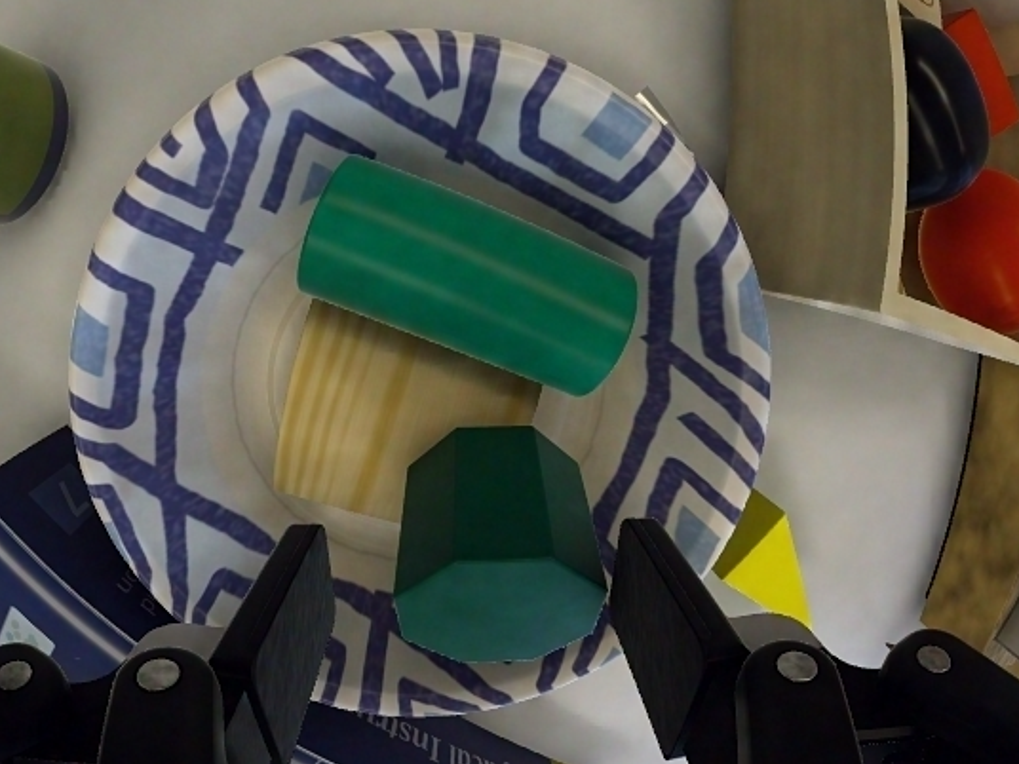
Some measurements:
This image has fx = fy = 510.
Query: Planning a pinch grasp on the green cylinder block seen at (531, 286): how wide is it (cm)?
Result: 2.7 centimetres.
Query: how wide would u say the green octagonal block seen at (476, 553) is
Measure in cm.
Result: 3.8 centimetres.
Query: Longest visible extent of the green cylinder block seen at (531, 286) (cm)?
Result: 5.9 centimetres.
